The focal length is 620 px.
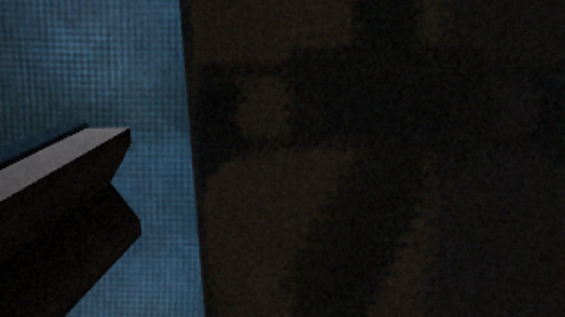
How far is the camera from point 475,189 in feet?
0.396

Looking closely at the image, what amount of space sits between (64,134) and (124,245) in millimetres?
21

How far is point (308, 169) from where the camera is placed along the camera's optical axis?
4.92 inches

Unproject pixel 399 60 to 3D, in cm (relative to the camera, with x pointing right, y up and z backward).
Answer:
(2.2, 1.9, -11.7)

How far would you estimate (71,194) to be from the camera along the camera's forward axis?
0.098 m

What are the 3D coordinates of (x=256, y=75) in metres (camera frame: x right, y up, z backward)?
(-0.005, 0.016, -0.122)

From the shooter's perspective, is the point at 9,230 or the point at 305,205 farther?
the point at 305,205

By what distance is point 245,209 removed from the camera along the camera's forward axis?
12.9 centimetres

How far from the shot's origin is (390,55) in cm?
11.7

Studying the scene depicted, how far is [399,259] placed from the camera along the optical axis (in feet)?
0.415

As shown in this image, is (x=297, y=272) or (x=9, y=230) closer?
(x=9, y=230)

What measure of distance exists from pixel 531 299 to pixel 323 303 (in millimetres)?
43

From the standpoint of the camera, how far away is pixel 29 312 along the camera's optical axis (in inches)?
3.36

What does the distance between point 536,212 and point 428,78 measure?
0.035m

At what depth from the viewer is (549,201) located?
119mm
